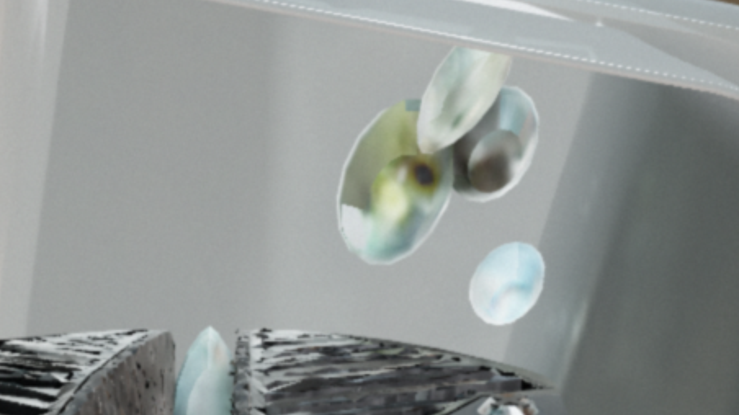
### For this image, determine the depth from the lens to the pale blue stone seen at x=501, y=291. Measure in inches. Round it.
8

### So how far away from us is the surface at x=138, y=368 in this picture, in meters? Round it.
0.14

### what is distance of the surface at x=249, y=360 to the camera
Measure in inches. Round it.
5

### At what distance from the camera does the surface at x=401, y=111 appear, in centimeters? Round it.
20

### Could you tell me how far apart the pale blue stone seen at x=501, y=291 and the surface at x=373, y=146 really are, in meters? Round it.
0.03

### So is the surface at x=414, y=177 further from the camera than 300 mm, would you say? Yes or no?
no

